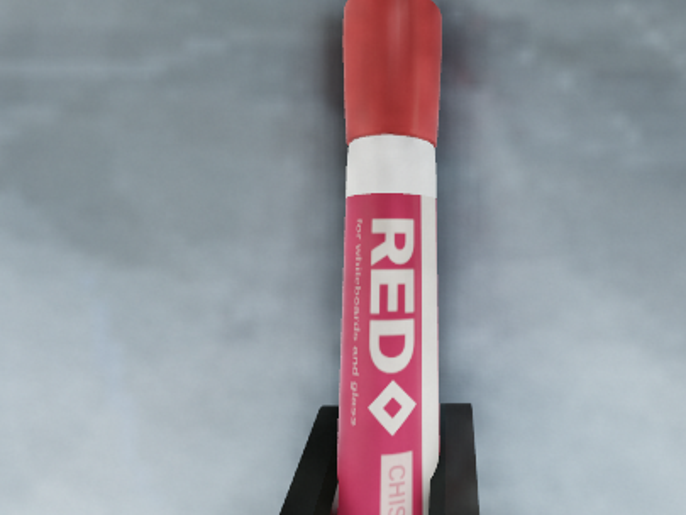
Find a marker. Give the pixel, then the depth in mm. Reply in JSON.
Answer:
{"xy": [402, 207], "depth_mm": 64}

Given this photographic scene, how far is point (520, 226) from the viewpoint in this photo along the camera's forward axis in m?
0.077

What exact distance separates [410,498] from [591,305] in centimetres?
5.2

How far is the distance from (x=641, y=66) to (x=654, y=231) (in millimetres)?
34

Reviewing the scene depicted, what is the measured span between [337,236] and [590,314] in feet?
0.189

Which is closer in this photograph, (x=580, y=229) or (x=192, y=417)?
(x=580, y=229)

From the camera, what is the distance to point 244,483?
0.371ft

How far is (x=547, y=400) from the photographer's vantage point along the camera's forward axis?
0.289ft

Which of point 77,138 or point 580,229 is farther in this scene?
point 77,138

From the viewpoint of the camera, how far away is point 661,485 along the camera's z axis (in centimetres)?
8.7

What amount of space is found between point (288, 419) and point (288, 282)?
0.034m

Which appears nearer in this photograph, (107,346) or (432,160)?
(432,160)

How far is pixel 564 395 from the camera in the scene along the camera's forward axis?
86 millimetres

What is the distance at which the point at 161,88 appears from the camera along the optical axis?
0.089m

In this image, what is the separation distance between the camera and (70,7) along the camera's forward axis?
0.090 meters

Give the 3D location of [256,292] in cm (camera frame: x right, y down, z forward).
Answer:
(-1.6, 0.6, 9.8)

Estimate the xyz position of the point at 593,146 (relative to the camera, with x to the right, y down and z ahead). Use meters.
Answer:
(0.051, -0.023, 0.069)

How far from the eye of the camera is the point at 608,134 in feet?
0.222
